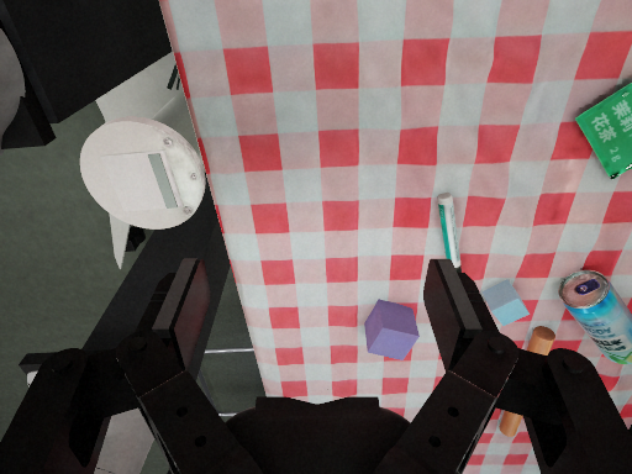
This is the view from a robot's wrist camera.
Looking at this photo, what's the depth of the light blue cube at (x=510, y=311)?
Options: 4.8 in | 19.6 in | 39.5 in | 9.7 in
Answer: 19.6 in
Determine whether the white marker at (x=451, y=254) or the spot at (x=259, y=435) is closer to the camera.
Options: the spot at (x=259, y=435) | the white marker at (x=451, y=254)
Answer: the spot at (x=259, y=435)
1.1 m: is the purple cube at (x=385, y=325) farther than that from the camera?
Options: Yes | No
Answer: No
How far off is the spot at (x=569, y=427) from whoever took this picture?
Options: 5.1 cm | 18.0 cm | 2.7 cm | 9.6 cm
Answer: 9.6 cm
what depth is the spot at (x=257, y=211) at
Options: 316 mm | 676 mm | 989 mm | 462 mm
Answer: 462 mm
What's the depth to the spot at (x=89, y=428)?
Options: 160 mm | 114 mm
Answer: 114 mm
